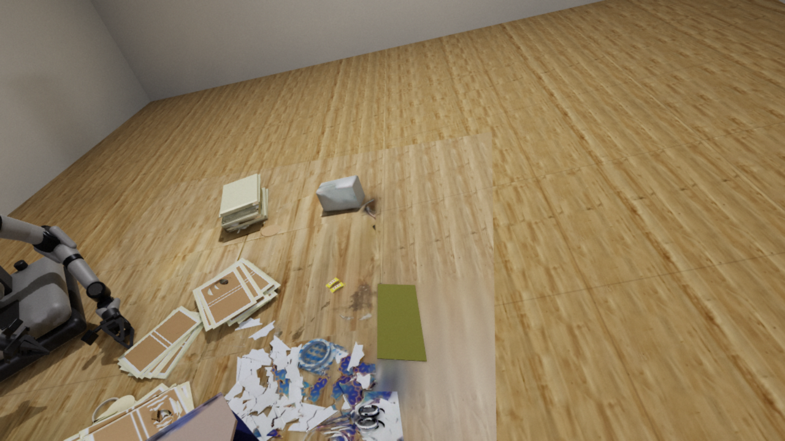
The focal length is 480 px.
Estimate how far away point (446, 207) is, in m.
1.84
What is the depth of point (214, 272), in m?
1.91
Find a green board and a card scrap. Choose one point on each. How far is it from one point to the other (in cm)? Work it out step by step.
Green board: at (406, 343), depth ~ 137.1 cm
Card scrap: at (249, 367), depth ~ 145.7 cm
Gap across the image ~ 48.4 cm
Depth gap = 145.7 - 137.1 = 8.6 cm
Straight-line distance = sqrt(gap across the image**2 + depth gap**2) = sqrt(48.4**2 + 8.6**2) = 49.2 cm
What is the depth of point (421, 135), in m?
2.38
